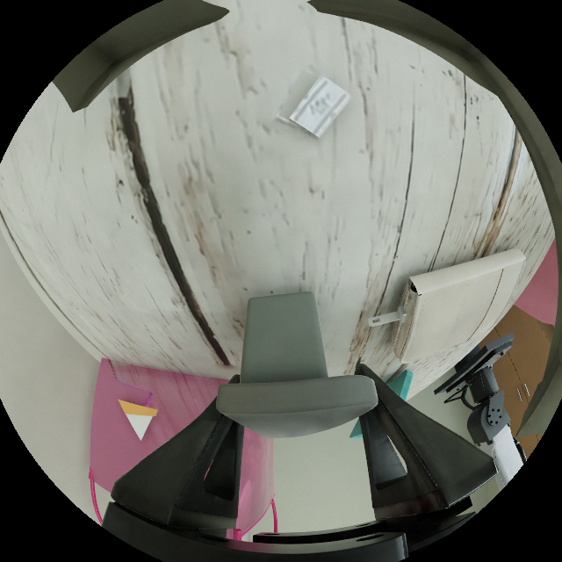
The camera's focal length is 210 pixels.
Query: Which one is more distant from the lens: the small white label near (317, 118) or the beige zip wallet near (489, 288)?
(A) the beige zip wallet
(B) the small white label
Result: (A)
Query: For this image, determine the depth of the grey angular block near (289, 349).
(A) 38.0 centimetres
(B) 3.8 centimetres
(C) 17.6 centimetres
(D) 8.2 centimetres
Result: (D)
Query: I'd like the distance from the camera to pixel (496, 281).
(A) 2.0 centimetres
(B) 8.8 centimetres
(C) 5.3 centimetres
(D) 3.2 centimetres
Result: (B)
Query: Hey, which is nearer the camera, pixel (248, 315) or pixel (133, 444)?
(A) pixel (248, 315)
(B) pixel (133, 444)
Result: (A)
